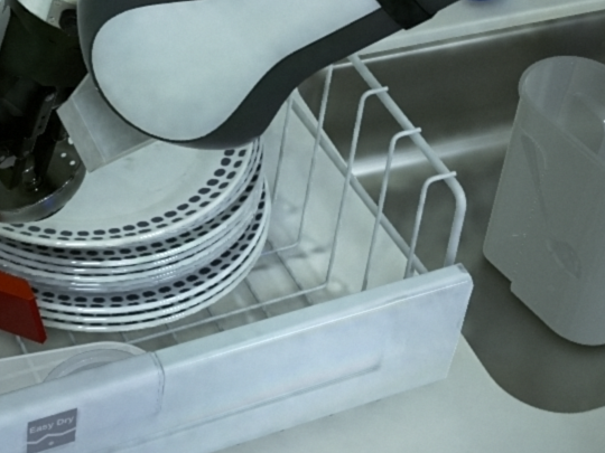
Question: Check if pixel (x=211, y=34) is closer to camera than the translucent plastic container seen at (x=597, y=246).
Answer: Yes.

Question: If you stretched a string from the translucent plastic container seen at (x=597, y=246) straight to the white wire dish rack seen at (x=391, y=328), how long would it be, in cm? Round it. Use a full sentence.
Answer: Taking depth into account, the translucent plastic container seen at (x=597, y=246) and the white wire dish rack seen at (x=391, y=328) are 35 cm apart.

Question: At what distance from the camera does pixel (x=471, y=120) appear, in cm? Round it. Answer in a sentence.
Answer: The distance between the camera and pixel (x=471, y=120) comes out to 155 cm.

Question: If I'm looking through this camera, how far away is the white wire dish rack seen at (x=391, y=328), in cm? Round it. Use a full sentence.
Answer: Along the camera's viewing axis, the white wire dish rack seen at (x=391, y=328) is 103 cm out.

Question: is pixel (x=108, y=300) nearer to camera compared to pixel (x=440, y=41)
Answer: Yes.

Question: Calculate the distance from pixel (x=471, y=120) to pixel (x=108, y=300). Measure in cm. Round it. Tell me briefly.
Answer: distance from pixel (x=471, y=120) to pixel (x=108, y=300) is roughly 54 cm

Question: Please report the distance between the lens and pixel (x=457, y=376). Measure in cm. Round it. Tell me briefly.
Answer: The camera sees pixel (x=457, y=376) at a depth of 116 cm.

